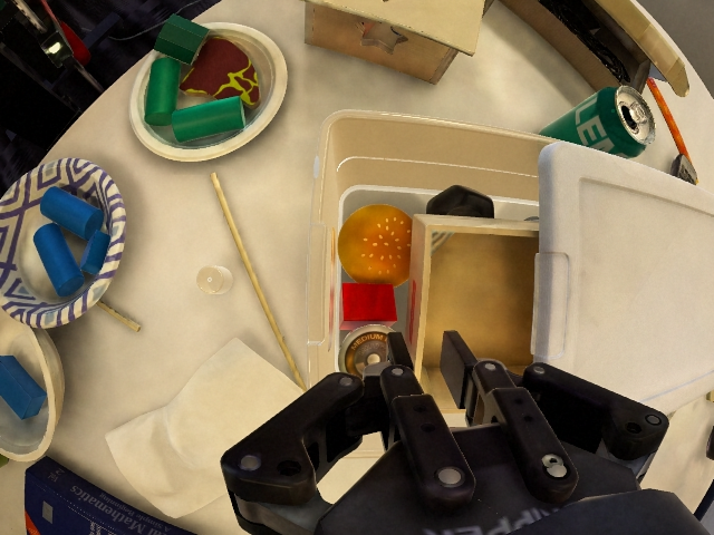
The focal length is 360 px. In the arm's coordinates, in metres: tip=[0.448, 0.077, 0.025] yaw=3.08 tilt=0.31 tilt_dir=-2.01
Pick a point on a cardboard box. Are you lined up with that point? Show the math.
Cardboard box: pixel (624, 13)
Spot straight below the gripper: (384, 328)
Gap right in the image ≈ 0.259 m
Gap up in the image ≈ 0.312 m
Image right, in the arm's axes = (cos(yaw), sin(yaw)) = (cos(3.08), sin(3.08)) = (-0.998, 0.062)
Image up, in the arm's axes = (-sin(yaw), cos(yaw)) = (-0.062, -0.998)
Move = gap right * image right + gap up * image up = 0.259 * (-0.998, 0.062) + 0.312 * (-0.062, -0.998) = (-0.278, -0.295) m
Goal = tip + move = (0.448, 0.077) + (-0.278, -0.295) = (0.170, -0.218) m
Distance to move = sqrt((-0.278)^2 + (-0.295)^2) = 0.405 m
Lined up (within 0.02 m)? 0.405 >= 0.02, so no
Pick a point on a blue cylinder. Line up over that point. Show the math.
Blue cylinder: pixel (61, 200)
Spot straight below the gripper: (384, 328)
Gap right in the image ≈ -0.274 m
Gap up in the image ≈ 0.100 m
Image right, in the arm's axes = (cos(yaw), sin(yaw)) = (cos(3.08), sin(3.08)) = (-0.998, 0.062)
Image up, in the arm's axes = (-sin(yaw), cos(yaw)) = (-0.062, -0.998)
Move = gap right * image right + gap up * image up = -0.274 * (-0.998, 0.062) + 0.100 * (-0.062, -0.998) = (0.267, -0.117) m
Goal = tip + move = (0.448, 0.077) + (0.267, -0.117) = (0.715, -0.040) m
Distance to move = sqrt(0.267^2 + (-0.117)^2) = 0.292 m
Already lined up (within 0.02 m)? 0.292 >= 0.02, so no
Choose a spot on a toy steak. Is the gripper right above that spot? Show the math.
Toy steak: pixel (216, 57)
Spot straight below the gripper: (384, 328)
Gap right in the image ≈ -0.146 m
Gap up in the image ≈ 0.238 m
Image right, in the arm's axes = (cos(yaw), sin(yaw)) = (cos(3.08), sin(3.08)) = (-0.998, 0.062)
Image up, in the arm's axes = (-sin(yaw), cos(yaw)) = (-0.062, -0.998)
Move = gap right * image right + gap up * image up = -0.146 * (-0.998, 0.062) + 0.238 * (-0.062, -0.998) = (0.131, -0.247) m
Goal = tip + move = (0.448, 0.077) + (0.131, -0.247) = (0.579, -0.170) m
Distance to move = sqrt(0.131^2 + (-0.247)^2) = 0.280 m
Lined up (within 0.02 m)? 0.280 >= 0.02, so no
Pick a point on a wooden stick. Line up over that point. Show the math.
Wooden stick: pixel (221, 197)
Spot straight below the gripper: (384, 328)
Gap right in the image ≈ -0.128 m
Gap up in the image ≈ 0.102 m
Image right, in the arm's axes = (cos(yaw), sin(yaw)) = (cos(3.08), sin(3.08)) = (-0.998, 0.062)
Image up, in the arm's axes = (-sin(yaw), cos(yaw)) = (-0.062, -0.998)
Move = gap right * image right + gap up * image up = -0.128 * (-0.998, 0.062) + 0.102 * (-0.062, -0.998) = (0.121, -0.110) m
Goal = tip + move = (0.448, 0.077) + (0.121, -0.110) = (0.569, -0.033) m
Distance to move = sqrt(0.121^2 + (-0.110)^2) = 0.164 m
Already lined up (within 0.02 m)? 0.164 >= 0.02, so no
